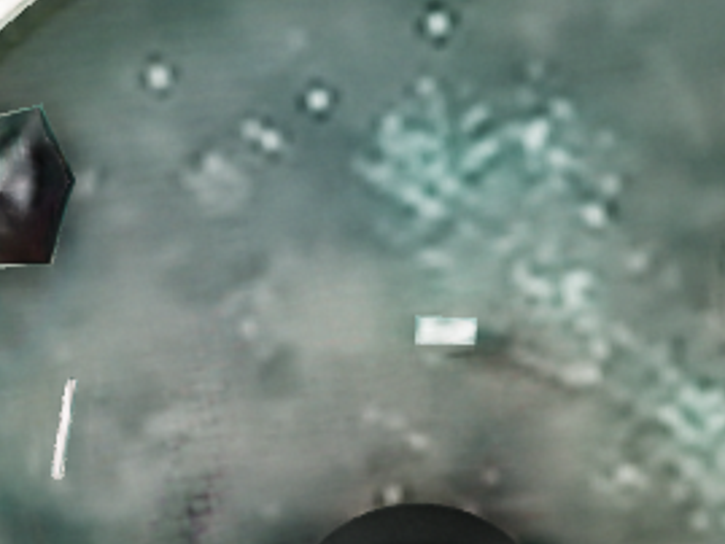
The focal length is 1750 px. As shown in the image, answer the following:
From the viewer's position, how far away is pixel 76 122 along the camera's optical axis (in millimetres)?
247

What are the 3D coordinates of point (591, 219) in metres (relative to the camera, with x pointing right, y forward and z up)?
(0.032, 0.245, 0.007)

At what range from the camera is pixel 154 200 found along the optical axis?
9.78 inches

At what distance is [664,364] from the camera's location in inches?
9.79

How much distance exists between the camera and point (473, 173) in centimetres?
24.5

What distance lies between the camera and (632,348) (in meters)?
0.25

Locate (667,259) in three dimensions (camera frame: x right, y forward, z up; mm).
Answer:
(43, 246, 2)

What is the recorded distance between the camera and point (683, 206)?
244 mm

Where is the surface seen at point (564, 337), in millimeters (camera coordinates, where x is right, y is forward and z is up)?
(29, 249, -9)

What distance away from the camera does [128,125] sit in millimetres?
247

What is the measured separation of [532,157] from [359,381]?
4.1 centimetres

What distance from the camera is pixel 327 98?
244mm

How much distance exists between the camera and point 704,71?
24.1cm
